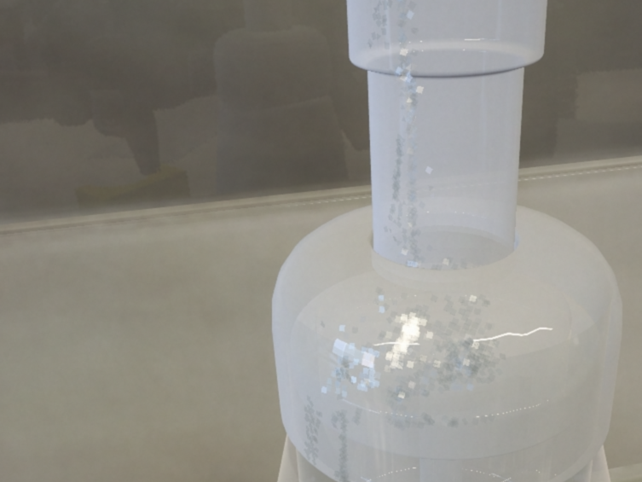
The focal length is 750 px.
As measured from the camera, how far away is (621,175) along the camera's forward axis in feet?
0.659

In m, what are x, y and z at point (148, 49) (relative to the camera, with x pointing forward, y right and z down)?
(0.177, -0.040, -0.044)

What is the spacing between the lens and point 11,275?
0.605ft

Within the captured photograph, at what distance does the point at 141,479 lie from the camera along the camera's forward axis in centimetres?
21.3

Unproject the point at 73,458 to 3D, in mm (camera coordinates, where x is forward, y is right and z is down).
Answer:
(206, -68, 60)

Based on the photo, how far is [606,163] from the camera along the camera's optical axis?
0.204m

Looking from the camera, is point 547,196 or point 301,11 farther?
point 547,196

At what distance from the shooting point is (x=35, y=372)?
195 mm

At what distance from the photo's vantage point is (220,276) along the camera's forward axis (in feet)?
0.634

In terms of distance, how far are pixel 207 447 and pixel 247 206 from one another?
0.073 metres

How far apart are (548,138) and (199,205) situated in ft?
0.312

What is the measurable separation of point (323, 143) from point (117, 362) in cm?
7.9

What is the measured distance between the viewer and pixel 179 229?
0.187 meters

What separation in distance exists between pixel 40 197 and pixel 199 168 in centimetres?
3.9

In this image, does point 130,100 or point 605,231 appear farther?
point 605,231

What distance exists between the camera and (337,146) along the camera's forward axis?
193mm

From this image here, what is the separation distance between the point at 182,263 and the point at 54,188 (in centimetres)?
3.5

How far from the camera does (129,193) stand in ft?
0.620

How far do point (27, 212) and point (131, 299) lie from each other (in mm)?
32

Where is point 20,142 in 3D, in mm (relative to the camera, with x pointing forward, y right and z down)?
(180, -70, -23)
